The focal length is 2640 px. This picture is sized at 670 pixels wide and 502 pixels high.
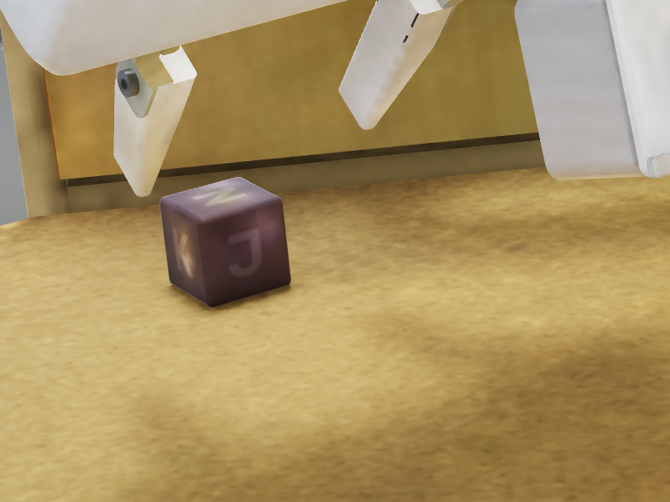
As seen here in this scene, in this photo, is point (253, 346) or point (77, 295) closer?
point (253, 346)

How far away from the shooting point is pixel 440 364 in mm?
808

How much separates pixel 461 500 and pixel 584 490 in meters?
0.03

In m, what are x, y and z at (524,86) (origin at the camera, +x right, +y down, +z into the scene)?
(0.069, -0.060, 0.965)

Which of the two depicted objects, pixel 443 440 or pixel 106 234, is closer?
pixel 443 440

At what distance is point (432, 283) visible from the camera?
872mm

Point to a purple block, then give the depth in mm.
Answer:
(247, 258), 871 mm

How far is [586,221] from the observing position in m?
0.91

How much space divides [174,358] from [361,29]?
179 millimetres

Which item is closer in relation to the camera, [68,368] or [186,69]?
[186,69]

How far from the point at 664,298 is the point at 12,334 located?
0.21 m

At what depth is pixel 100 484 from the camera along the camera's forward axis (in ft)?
2.46

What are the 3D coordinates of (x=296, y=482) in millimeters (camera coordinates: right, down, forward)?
(-11, 65, 739)

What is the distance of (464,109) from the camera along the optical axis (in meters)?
0.97

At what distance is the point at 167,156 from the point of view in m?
0.97

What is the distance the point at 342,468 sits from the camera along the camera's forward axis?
0.74 m

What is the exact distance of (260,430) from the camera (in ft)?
2.54

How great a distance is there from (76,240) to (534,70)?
0.34m
